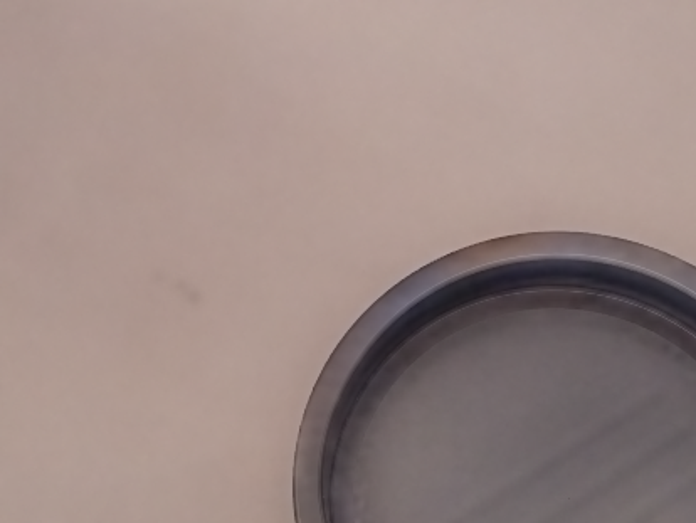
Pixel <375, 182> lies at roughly forty-one centimetres from the camera.
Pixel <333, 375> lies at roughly thirty-three centimetres from the camera.
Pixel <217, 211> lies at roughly forty-one centimetres from the camera.
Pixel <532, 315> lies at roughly thirty-five centimetres from the camera.
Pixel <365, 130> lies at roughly forty-one centimetres from the camera.
